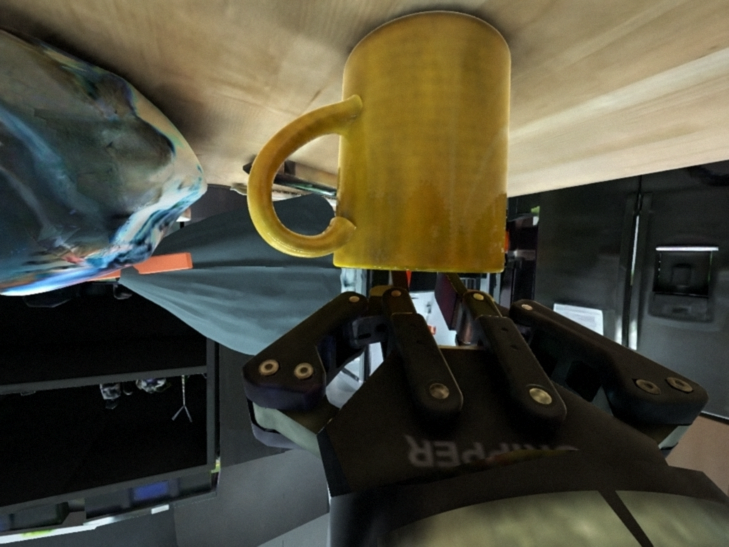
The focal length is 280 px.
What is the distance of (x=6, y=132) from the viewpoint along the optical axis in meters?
0.112

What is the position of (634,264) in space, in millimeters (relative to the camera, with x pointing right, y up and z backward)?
(1450, 48, -1519)

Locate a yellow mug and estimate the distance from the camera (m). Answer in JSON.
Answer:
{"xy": [405, 201], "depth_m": 0.110}

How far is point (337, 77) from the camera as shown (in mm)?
153

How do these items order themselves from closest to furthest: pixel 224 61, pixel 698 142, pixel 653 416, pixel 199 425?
1. pixel 653 416
2. pixel 224 61
3. pixel 698 142
4. pixel 199 425

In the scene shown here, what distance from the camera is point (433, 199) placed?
0.357 ft

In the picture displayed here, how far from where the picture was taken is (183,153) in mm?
178

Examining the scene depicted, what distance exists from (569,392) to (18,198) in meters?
0.220

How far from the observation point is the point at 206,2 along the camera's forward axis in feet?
0.361

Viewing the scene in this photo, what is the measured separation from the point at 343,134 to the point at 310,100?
0.211 ft

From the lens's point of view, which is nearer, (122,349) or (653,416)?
(653,416)

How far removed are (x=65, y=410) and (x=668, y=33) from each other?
1875 mm

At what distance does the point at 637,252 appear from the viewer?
1.507 metres

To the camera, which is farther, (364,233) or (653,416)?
(364,233)

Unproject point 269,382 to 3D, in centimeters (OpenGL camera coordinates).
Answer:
(-2.6, -3.0, -7.7)

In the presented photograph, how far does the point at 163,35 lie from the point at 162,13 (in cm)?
1.4

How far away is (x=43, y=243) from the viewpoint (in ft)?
0.423

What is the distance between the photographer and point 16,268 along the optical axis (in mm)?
130
